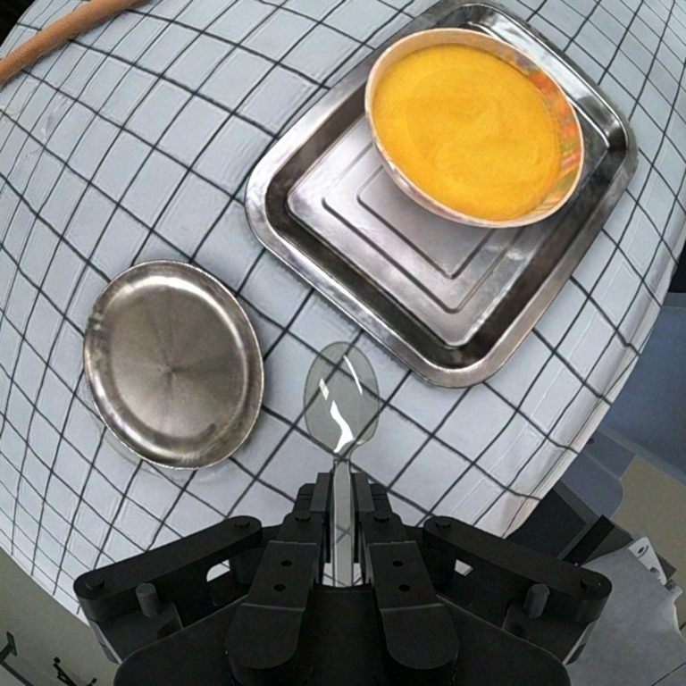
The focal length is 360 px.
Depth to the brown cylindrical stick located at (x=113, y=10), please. roughly 16.4 cm
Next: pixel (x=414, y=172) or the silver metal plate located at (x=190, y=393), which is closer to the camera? pixel (x=414, y=172)
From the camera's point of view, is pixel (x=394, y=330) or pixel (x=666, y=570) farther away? pixel (x=666, y=570)
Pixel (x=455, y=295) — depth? roughly 20.7 cm
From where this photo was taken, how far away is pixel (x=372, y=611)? roughly 6.0 cm
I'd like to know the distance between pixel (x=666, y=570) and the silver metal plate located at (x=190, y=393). roughly 52.2 cm
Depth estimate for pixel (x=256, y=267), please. roughly 20.6 cm
